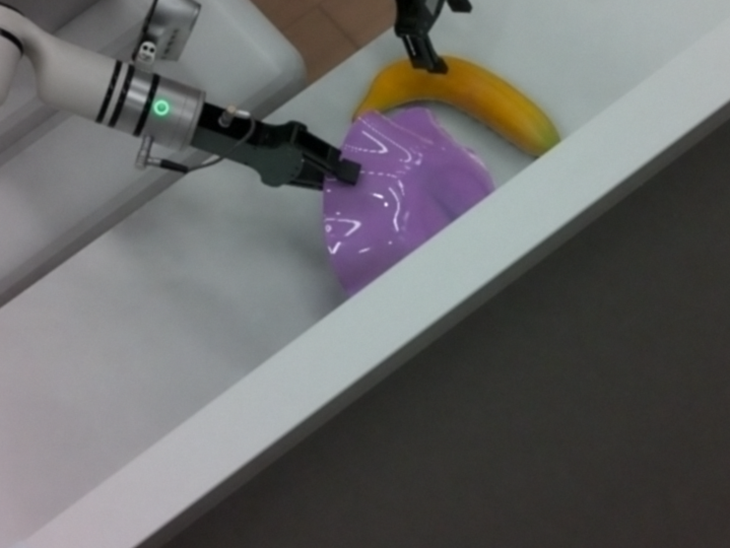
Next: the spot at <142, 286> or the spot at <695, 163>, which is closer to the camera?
spot at <695, 163>
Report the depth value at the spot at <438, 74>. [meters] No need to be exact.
3.4
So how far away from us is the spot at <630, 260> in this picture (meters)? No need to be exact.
2.3
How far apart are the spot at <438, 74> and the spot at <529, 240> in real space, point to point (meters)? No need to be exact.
1.2
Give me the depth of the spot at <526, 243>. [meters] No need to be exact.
2.2
